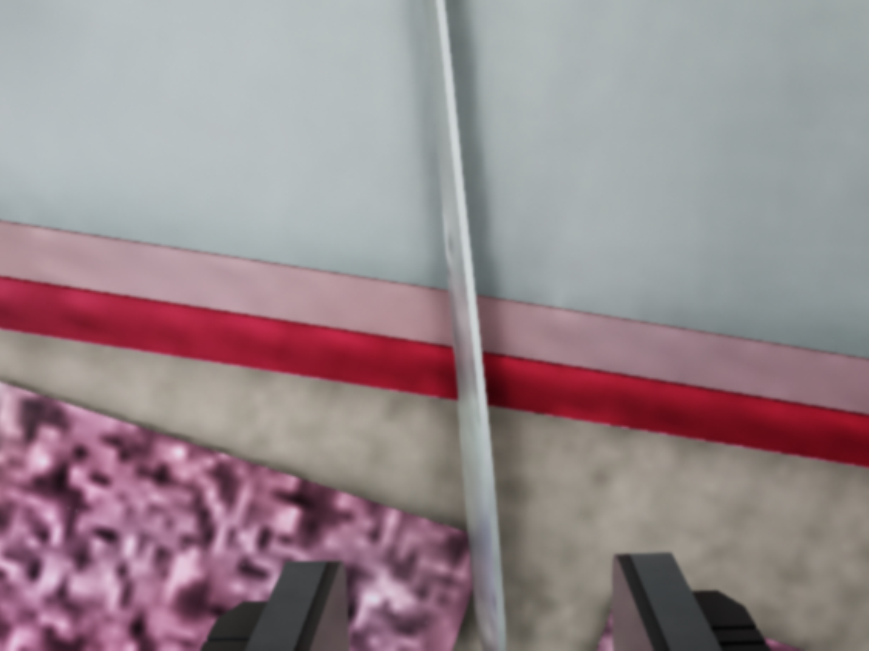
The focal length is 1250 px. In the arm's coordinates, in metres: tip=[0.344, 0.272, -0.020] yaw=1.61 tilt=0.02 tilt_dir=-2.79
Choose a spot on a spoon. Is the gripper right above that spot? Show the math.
Spoon: at (481, 529)
Where the gripper would land: (480, 536)
Offset right in the picture ≈ 0.000 m
Offset up in the picture ≈ 0.002 m
Picture right, in the arm's axes = (cos(yaw), sin(yaw)) = (cos(1.61), sin(1.61)) = (-0.039, 0.999)
Picture up, in the arm's axes = (-sin(yaw), cos(yaw)) = (-0.999, -0.039)
Move = offset right · picture right + offset up · picture up = 0.000 · (-0.039, 0.999) + 0.002 · (-0.999, -0.039) = (-0.002, 0.000) m
New position = tip + move = (0.344, 0.272) + (-0.002, 0.000) = (0.342, 0.272) m
Length of the move = √((-0.002)² + 0.000²) = 0.002 m
Lined up (within 0.02 m)? 0.002 < 0.02, so yes
